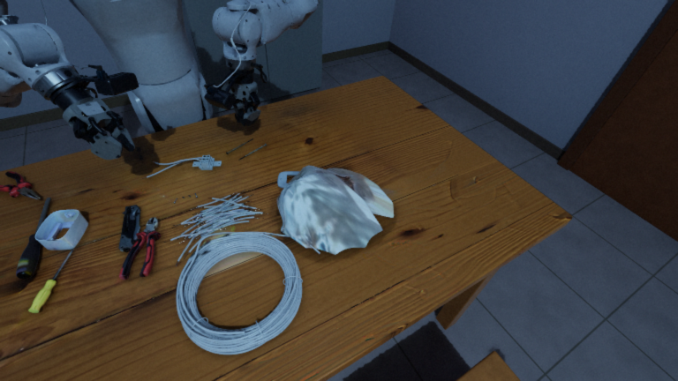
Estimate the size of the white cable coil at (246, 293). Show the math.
True size ≈ 23.7 cm
Opposite edges: (176, 293), (301, 293)
Apparent size = 301 - 176 = 125 px
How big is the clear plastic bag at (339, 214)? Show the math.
True size ≈ 24.3 cm
Opposite edges: (289, 181), (372, 236)
Apparent size = √((372 - 289)² + (236 - 181)²) = 100 px
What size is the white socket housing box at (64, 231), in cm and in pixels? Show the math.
True size ≈ 9.1 cm
Opposite edges: (47, 216), (78, 243)
Apparent size = √((78 - 47)² + (243 - 216)²) = 41 px
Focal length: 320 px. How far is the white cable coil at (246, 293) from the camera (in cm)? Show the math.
Depth = focal length · true size / apparent size = 320 · 23.7 / 125 = 60.7 cm
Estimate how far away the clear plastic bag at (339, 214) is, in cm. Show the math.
Depth = focal length · true size / apparent size = 320 · 24.3 / 100 = 77.8 cm
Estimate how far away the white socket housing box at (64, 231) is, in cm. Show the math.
Depth = focal length · true size / apparent size = 320 · 9.1 / 41 = 71.0 cm
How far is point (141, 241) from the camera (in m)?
0.731
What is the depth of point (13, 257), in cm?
70.6
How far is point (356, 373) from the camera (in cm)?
126.7
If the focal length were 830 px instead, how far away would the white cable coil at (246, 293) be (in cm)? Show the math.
Depth = focal length · true size / apparent size = 830 · 23.7 / 125 = 157.4 cm
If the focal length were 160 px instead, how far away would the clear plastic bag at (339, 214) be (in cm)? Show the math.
Depth = focal length · true size / apparent size = 160 · 24.3 / 100 = 38.9 cm
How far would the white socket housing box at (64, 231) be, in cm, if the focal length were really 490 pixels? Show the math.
Depth = focal length · true size / apparent size = 490 · 9.1 / 41 = 108.8 cm
